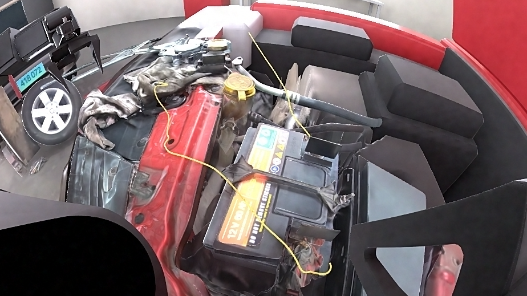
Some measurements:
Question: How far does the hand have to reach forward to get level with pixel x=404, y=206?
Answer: 6.8 inches.

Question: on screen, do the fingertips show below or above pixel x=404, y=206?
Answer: Below.

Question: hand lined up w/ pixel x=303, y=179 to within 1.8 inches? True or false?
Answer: False.

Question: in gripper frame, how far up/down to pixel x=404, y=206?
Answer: Down by 1.4 inches.

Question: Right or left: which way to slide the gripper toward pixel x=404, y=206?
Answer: Right.

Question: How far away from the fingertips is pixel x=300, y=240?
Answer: 8.0 inches.

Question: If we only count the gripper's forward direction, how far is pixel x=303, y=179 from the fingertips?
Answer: 9.4 inches.

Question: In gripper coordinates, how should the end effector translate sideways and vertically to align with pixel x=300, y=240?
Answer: Right by 2.7 inches, then down by 2.8 inches.

